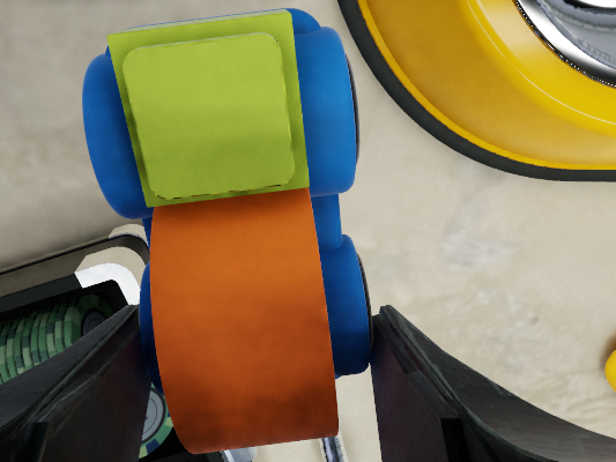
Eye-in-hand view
<question>Range to the spot at pixel (95,366)?</question>
<answer>Roughly 10.5 centimetres</answer>
<question>Which would the camera see as farther away: the spot at pixel (409,311) or the spot at pixel (309,56)?</question>
<answer>The spot at pixel (409,311)</answer>
<question>The spot at pixel (191,269) is how far from the camera?</question>
<answer>Roughly 10.2 centimetres</answer>
<question>How far from the camera would you say the spot at pixel (259,351) is?</question>
<answer>Roughly 10.0 centimetres</answer>
<question>In this picture, how far from the camera is the spot at pixel (19,30)?</question>
<answer>Roughly 19.1 centimetres</answer>
<question>depth of the spot at pixel (427,370)</question>
<answer>Roughly 9.9 centimetres</answer>
